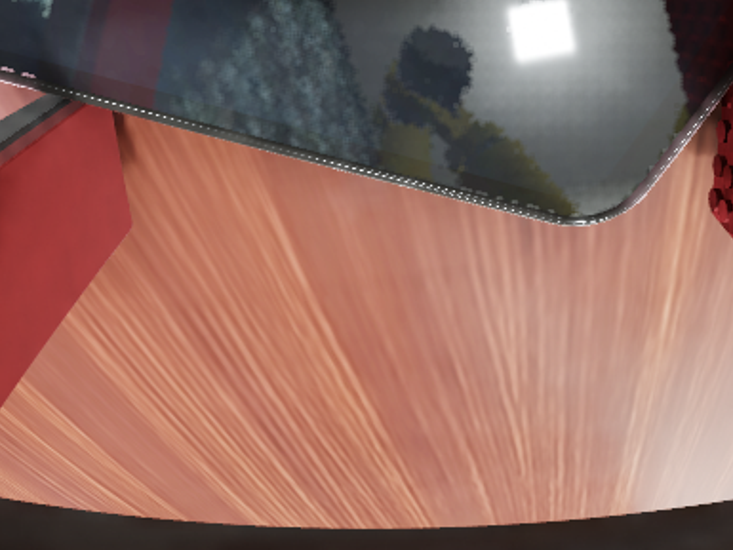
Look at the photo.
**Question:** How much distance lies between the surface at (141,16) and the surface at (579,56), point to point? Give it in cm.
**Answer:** 5.1 centimetres

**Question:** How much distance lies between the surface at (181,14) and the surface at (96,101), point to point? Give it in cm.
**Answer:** 1.9 centimetres

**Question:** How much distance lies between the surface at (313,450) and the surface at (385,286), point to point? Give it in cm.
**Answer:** 7.9 centimetres

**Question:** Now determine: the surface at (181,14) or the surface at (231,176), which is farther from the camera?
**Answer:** the surface at (231,176)

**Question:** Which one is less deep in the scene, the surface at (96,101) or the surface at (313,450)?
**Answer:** the surface at (96,101)

